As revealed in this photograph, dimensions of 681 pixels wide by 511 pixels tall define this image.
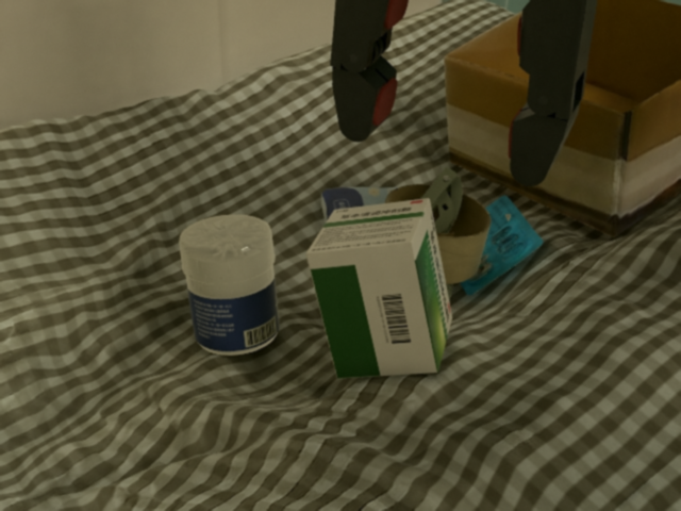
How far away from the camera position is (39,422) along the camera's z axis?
0.57 m

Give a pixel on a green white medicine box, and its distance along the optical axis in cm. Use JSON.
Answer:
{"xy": [380, 282], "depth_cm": 53.8}

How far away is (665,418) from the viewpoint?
0.52 metres

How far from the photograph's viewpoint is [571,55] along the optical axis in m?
0.55

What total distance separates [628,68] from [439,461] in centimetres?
53.1

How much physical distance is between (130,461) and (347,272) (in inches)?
6.84

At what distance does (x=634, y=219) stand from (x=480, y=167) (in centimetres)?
13.9

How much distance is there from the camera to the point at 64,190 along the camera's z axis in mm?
710

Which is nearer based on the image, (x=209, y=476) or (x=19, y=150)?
(x=209, y=476)

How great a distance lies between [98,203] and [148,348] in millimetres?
151

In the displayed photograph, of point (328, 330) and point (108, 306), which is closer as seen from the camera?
point (328, 330)

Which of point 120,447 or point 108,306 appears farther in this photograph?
point 108,306

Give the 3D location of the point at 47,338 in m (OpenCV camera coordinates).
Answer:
(-0.198, 0.056, 0.609)

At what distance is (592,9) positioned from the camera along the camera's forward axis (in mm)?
555

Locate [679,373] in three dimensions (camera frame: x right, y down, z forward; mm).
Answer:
(202, 70, 537)

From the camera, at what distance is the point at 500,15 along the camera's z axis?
3.342ft

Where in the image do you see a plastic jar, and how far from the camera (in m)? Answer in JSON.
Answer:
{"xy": [231, 322], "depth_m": 0.603}

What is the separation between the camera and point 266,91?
0.86 meters

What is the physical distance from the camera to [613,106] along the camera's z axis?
871 millimetres
